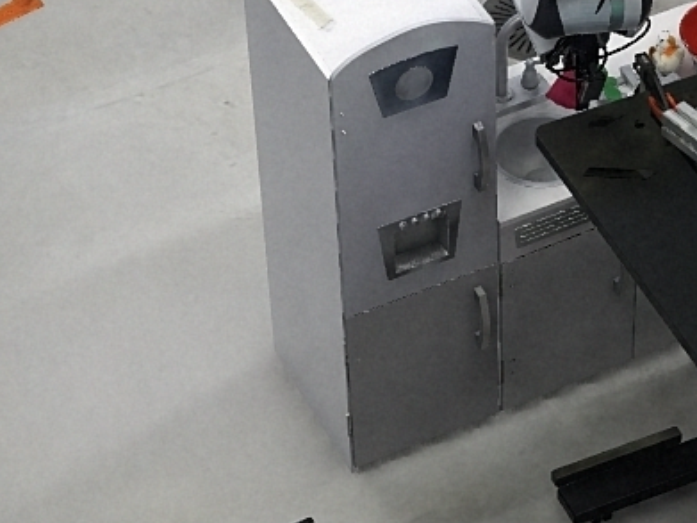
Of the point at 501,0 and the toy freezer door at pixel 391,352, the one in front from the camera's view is the toy freezer door at pixel 391,352.
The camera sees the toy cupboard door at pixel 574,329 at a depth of 445 centimetres.
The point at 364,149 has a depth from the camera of 397 centimetres.
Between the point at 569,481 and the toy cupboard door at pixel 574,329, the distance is 26 centimetres.
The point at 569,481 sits 433 centimetres from the camera.
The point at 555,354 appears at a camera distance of 447 centimetres.
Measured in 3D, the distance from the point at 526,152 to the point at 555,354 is 33 centimetres.
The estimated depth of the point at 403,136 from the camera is 399 centimetres.
